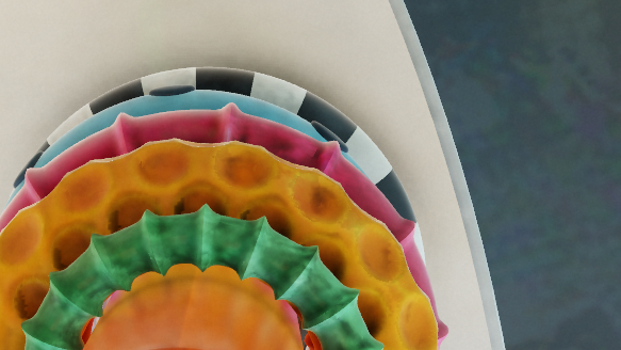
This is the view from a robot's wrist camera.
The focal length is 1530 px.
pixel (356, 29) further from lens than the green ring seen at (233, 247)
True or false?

true

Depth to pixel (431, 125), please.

39 centimetres

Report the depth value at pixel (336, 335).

26 centimetres

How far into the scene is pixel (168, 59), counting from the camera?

38 centimetres

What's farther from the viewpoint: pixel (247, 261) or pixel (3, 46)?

pixel (3, 46)

